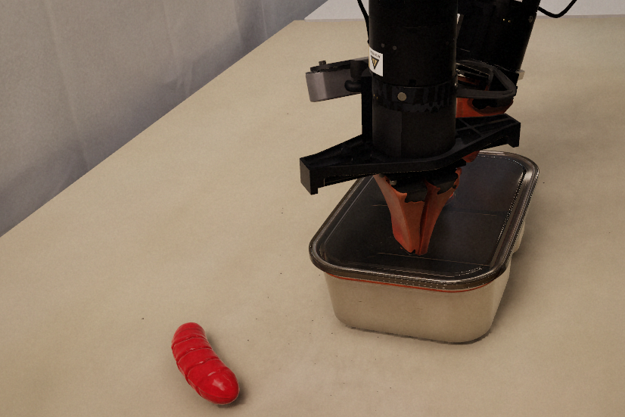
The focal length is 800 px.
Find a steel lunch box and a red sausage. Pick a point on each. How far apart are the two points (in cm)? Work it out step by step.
Steel lunch box: pixel (420, 309), depth: about 59.3 cm
Red sausage: pixel (207, 362), depth: about 57.2 cm
Difference in the image plane: about 15.8 cm
Depth difference = 59.3 - 57.2 = 2.1 cm
Distance = sqrt(difference in the image plane^2 + depth difference^2) = sqrt(15.8^2 + 2.1^2) = 15.9 cm
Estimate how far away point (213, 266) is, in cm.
74.8
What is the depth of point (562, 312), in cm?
62.4
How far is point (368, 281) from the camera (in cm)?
59.5
